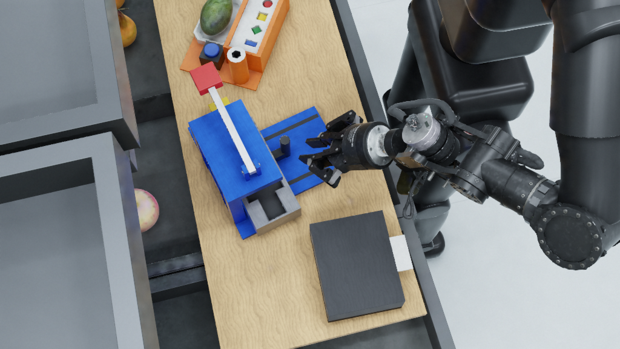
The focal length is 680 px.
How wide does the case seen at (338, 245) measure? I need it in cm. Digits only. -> 15.7
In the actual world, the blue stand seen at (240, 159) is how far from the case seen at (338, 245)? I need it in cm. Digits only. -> 21.9
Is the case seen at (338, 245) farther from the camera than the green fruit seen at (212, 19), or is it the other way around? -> green fruit
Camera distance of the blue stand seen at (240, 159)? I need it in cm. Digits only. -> 113.1
